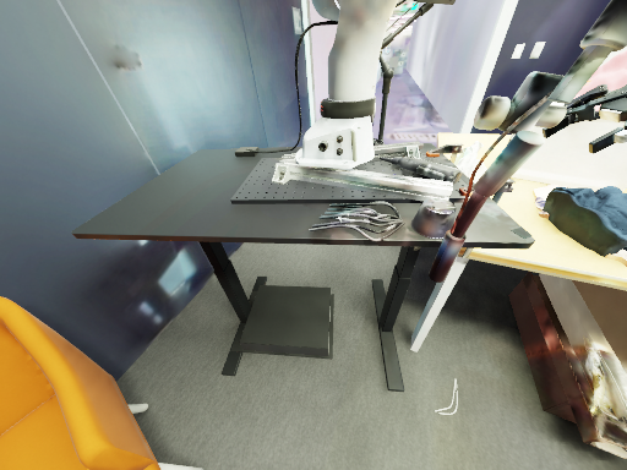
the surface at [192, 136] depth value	124.1 centimeters
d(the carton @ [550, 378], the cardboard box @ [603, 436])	22.0 centimeters
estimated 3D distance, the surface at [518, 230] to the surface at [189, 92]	154.9 centimeters
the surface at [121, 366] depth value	109.4 centimeters
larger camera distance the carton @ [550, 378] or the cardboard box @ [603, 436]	The carton
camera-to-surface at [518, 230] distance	41.2 centimeters
